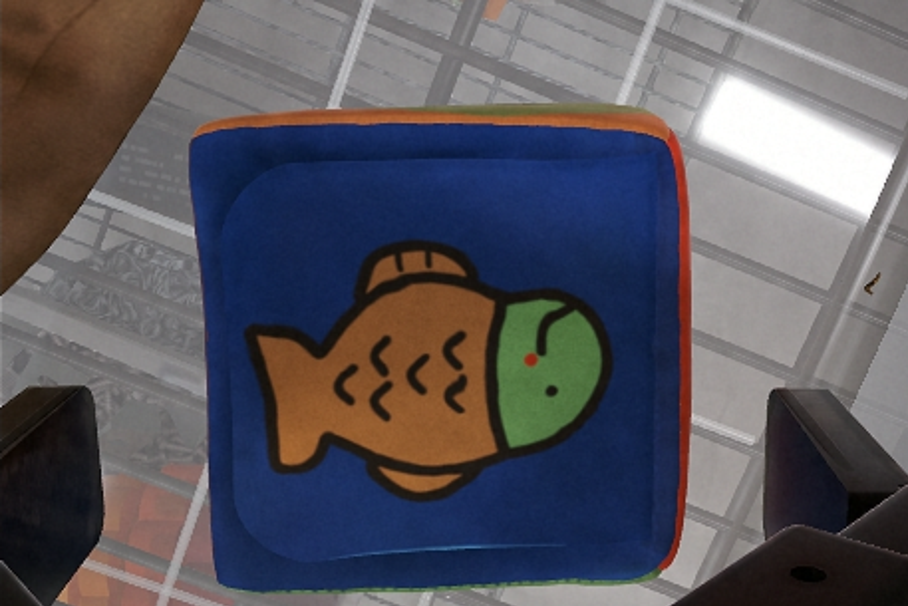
The z-distance from the camera to the toy cube is one hundred seventy-seven millimetres.
Edge to edge, the toy cube spans seventy-seven millimetres.
